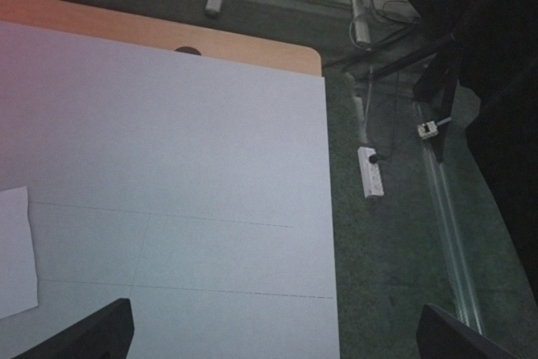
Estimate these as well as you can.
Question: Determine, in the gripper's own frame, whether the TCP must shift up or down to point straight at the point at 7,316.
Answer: Down.

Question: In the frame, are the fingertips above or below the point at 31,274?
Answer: Below.

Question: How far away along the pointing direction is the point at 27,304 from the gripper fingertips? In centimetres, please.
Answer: Roughly 20.7 centimetres.

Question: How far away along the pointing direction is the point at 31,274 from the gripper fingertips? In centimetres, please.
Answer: Roughly 23.1 centimetres.

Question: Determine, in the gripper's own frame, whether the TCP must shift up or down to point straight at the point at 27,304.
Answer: Down.

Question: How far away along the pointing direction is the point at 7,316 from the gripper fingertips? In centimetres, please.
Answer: Roughly 19.6 centimetres.

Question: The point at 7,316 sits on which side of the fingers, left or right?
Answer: Left.

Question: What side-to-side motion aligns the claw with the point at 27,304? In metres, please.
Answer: Left 0.272 metres.

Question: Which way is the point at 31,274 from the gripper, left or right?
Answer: Left.

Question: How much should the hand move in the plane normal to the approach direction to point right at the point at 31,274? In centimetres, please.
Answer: Left 27.8 centimetres, then down 16.0 centimetres.

